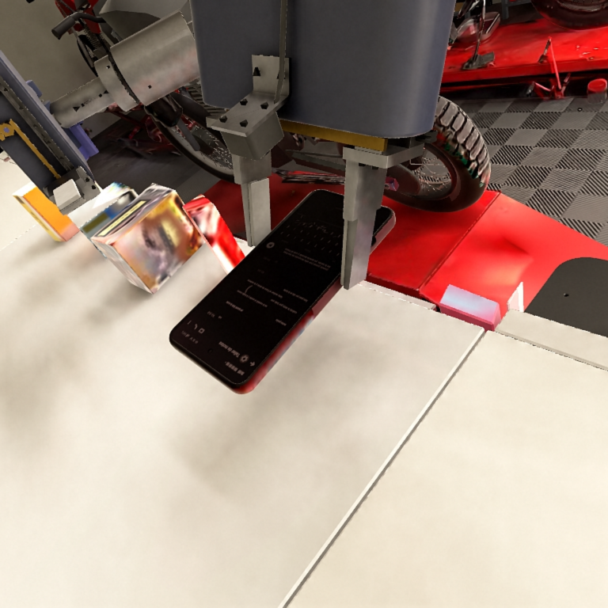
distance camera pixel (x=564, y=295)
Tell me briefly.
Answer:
112.0cm from the camera.
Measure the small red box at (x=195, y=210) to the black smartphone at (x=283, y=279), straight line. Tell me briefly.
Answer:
Close to 17.3cm.
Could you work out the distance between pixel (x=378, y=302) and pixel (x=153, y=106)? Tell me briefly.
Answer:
Around 188.4cm.
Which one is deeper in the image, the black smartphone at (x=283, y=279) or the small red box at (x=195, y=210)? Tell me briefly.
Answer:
The small red box is more distant.
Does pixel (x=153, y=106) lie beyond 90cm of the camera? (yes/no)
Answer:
Yes
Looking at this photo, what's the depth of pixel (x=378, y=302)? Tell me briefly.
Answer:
37.5cm, roughly.
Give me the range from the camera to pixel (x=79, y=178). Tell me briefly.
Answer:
35.5cm from the camera.
